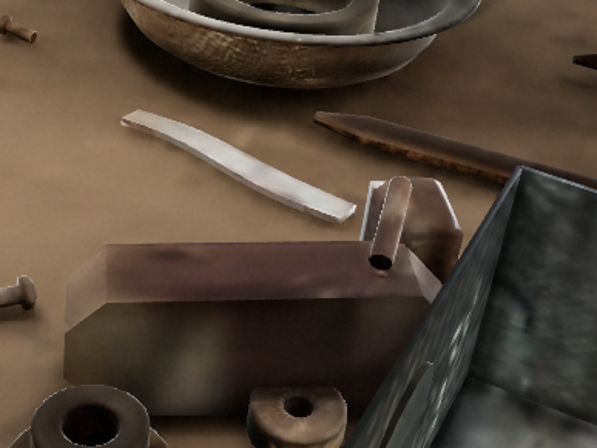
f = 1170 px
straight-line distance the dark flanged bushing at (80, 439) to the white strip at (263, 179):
89 millimetres.
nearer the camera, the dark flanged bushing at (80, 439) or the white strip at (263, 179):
The dark flanged bushing.
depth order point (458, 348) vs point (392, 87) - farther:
Point (392, 87).
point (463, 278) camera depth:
163 millimetres.
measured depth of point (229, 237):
235 millimetres.
